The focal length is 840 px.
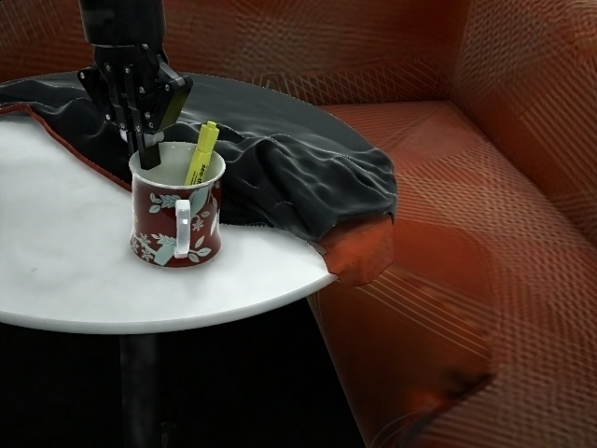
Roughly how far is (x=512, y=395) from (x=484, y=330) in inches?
5.16

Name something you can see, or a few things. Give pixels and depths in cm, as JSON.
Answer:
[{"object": "mug", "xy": [175, 229], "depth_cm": 79.5}, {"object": "yellow marker", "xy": [201, 159], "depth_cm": 82.4}]

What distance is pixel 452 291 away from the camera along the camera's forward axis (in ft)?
4.21

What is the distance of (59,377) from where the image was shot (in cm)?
168.7

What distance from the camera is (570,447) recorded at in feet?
3.38

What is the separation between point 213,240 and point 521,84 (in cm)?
101.7

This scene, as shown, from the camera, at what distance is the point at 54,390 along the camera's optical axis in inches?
65.14

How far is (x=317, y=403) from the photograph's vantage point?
5.514ft

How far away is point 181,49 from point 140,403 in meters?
0.83

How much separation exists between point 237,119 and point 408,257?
40.3 cm

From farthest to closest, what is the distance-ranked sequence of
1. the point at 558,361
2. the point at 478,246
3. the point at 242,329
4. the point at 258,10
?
the point at 242,329
the point at 258,10
the point at 478,246
the point at 558,361

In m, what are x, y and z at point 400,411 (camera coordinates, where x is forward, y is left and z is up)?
(1.079, -0.131, -0.240)

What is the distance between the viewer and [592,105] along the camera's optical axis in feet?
4.76

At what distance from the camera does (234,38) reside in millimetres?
1746

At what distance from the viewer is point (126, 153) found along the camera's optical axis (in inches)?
38.35

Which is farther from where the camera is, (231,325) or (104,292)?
(231,325)

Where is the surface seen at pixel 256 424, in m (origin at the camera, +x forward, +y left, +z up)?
(1.619, 0.082, -0.385)

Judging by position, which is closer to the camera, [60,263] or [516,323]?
[60,263]
